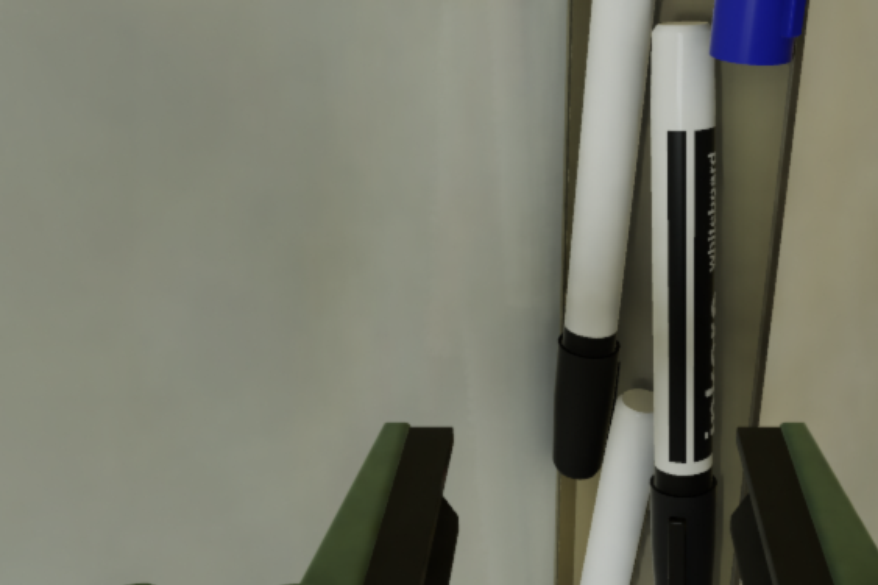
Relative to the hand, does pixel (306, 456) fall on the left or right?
Left
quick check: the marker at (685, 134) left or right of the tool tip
Right
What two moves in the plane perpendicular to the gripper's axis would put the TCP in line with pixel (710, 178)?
2 centimeters right; 4 centimeters up
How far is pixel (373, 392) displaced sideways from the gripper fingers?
5 centimeters left
